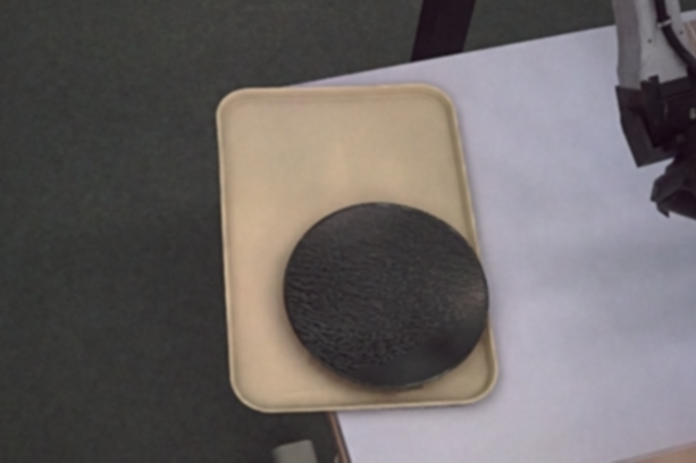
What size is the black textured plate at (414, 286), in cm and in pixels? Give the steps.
Actual span ~ 20.7 cm
Opposite edges: (294, 249), (478, 341)
Span in pixels = sqrt((478 - 294)**2 + (341 - 249)**2) = 206 px
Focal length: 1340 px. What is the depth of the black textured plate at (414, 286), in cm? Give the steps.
Distance = focal length * actual span / span in pixels = 1340 * 20.7 / 206 = 134.7 cm
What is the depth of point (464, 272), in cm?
137.9
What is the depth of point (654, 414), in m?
1.326
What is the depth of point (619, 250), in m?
1.426
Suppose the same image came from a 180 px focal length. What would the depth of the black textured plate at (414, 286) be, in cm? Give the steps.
Distance = focal length * actual span / span in pixels = 180 * 20.7 / 206 = 18.1 cm
